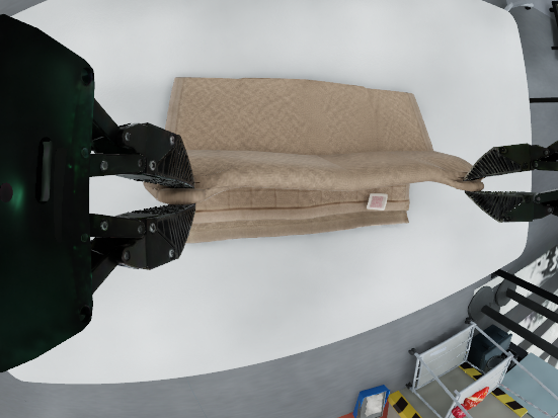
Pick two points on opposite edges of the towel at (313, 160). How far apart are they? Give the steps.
Actual size ≈ 19.8 cm
Edges: (313, 80), (313, 233)
Size in pixels = 233 - 80 = 153 px
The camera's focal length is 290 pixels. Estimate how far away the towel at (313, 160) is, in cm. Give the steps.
Depth = focal length × actual size / size in pixels = 290 × 19.8 / 153 = 37.5 cm
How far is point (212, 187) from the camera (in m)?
0.203
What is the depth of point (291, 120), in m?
0.326
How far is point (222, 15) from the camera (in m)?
0.312
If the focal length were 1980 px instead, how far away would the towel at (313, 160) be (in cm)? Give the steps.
Depth = focal length × actual size / size in pixels = 1980 × 19.8 / 153 = 256.2 cm
